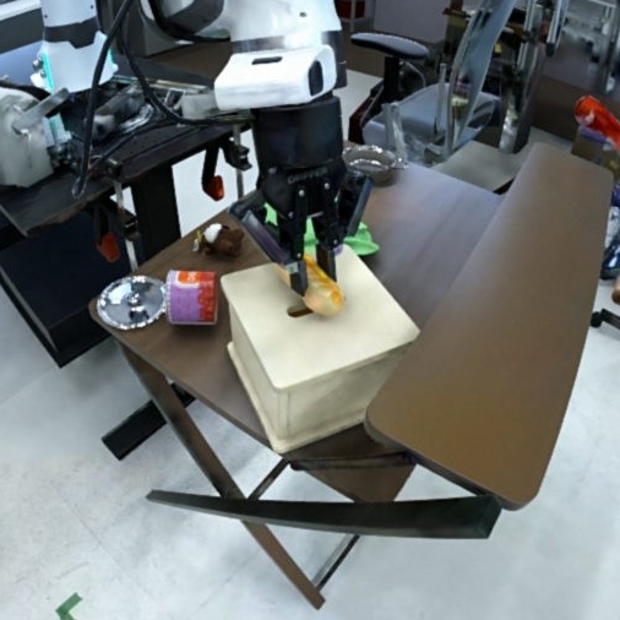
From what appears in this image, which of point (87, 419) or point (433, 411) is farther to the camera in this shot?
point (87, 419)

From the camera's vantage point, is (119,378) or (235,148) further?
(119,378)

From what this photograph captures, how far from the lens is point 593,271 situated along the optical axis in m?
0.489

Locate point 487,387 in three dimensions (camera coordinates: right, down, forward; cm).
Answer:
(14.5, 6.6, 37.7)

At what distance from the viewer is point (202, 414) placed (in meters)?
1.299

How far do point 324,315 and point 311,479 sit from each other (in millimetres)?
845

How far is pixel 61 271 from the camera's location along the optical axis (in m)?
1.287

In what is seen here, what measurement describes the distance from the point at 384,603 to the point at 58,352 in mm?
1035

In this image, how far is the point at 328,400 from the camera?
454mm

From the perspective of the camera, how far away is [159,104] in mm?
306

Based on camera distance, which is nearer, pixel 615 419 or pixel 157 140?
pixel 157 140

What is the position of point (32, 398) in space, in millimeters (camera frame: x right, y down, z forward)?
(-826, 289, 1279)

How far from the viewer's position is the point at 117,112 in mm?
759

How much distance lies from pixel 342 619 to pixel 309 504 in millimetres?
648

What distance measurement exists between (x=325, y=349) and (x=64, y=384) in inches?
47.09

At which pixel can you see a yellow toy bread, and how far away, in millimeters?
(327, 292), 431 millimeters

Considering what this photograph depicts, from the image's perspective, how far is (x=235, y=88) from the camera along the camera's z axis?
284mm

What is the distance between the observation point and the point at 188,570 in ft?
3.254

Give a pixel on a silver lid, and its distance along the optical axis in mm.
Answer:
(139, 304), 594 mm
